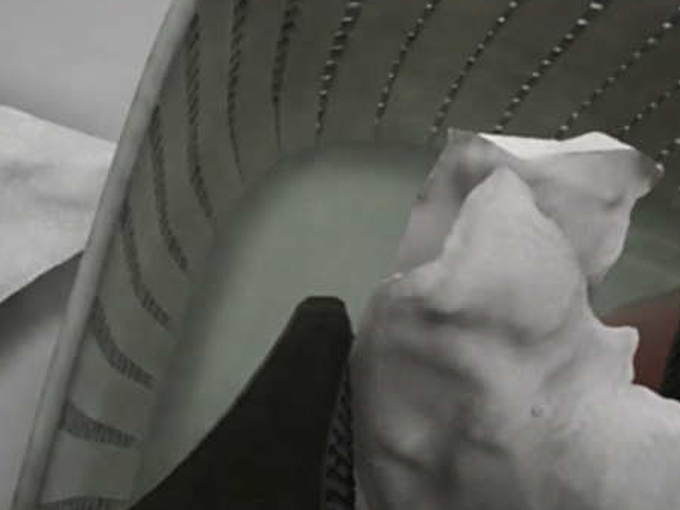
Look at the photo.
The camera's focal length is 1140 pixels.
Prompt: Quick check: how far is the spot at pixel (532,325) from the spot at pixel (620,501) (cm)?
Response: They're about 1.7 centimeters apart.

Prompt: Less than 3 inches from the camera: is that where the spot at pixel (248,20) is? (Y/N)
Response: N

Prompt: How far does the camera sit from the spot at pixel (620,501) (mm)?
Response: Maybe 93 millimeters.

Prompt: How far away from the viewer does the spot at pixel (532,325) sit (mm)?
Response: Maybe 90 millimeters.

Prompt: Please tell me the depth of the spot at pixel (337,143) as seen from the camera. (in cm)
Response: Roughly 21.4 centimeters.

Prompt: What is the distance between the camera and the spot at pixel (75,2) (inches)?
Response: 8.5 inches or so.

